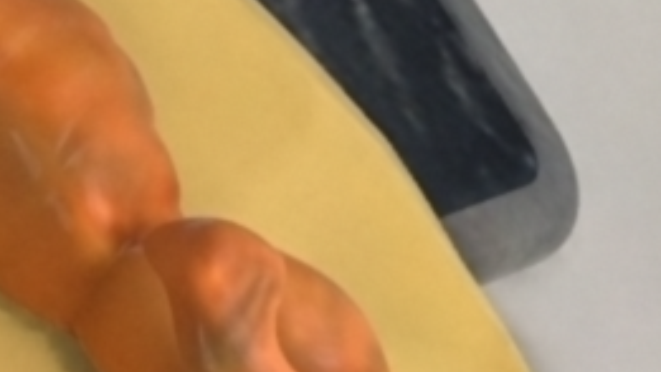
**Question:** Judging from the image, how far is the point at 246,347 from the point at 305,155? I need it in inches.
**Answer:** Around 1.8 inches.

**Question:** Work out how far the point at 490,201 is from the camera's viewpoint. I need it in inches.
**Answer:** Around 19.8 inches.

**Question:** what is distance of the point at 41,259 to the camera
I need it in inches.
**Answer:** Around 16.7 inches.

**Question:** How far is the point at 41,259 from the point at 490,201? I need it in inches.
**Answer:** Around 3.5 inches.

